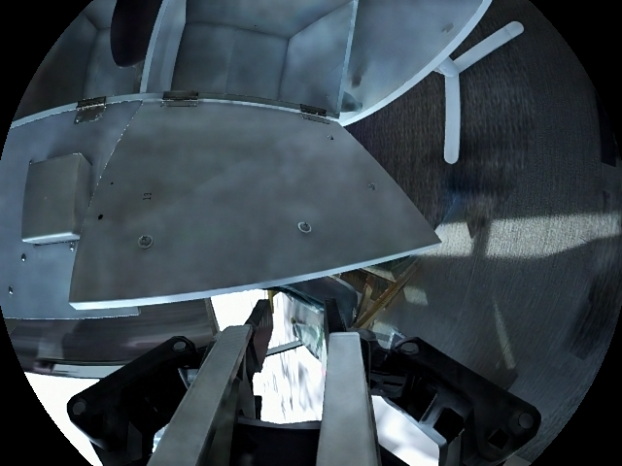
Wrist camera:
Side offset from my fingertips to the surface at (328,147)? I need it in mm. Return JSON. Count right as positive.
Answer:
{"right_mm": 27}
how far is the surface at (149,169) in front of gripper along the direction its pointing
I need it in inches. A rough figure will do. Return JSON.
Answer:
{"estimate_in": 1}
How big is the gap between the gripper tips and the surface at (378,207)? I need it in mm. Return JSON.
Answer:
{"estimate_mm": 124}
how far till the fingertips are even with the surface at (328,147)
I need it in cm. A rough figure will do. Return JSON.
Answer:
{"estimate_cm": 15}
